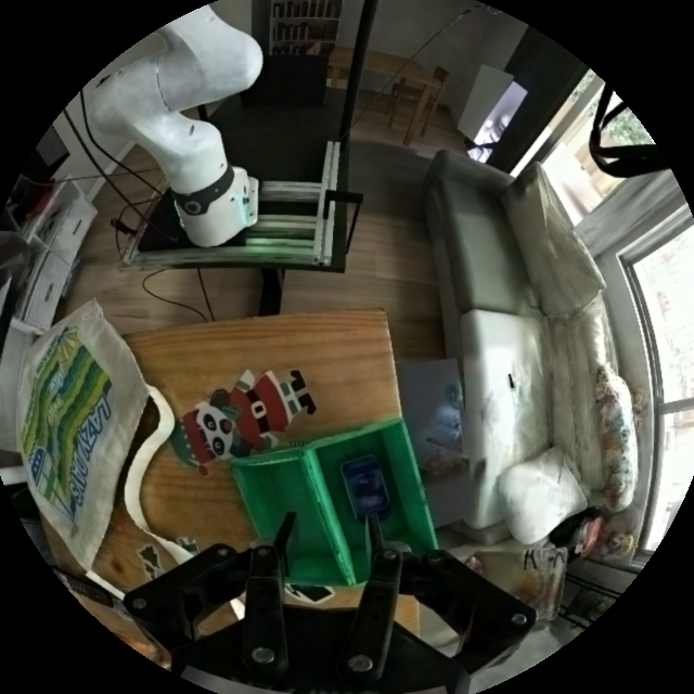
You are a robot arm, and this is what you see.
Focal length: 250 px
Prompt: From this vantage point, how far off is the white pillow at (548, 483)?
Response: Approximately 72.5 cm.

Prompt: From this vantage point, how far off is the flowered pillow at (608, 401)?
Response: Approximately 67.6 cm.

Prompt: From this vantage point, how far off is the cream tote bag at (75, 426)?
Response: Approximately 16.8 cm.

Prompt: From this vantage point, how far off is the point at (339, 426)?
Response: Approximately 24.1 cm.

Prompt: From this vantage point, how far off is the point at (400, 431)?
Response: Approximately 19.2 cm.

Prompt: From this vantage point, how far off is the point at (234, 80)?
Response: Approximately 16.6 cm.

